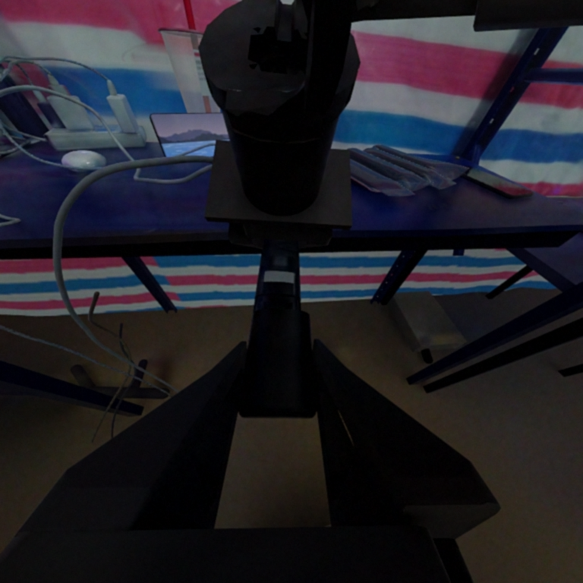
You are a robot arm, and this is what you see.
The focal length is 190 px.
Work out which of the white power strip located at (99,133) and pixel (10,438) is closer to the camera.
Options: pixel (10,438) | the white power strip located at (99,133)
the white power strip located at (99,133)

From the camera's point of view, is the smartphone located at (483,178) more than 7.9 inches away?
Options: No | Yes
Yes

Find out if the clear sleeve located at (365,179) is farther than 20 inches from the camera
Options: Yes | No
No

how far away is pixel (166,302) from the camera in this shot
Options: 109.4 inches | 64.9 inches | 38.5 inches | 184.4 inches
38.5 inches

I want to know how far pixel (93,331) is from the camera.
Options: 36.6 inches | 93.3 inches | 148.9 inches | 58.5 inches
36.6 inches

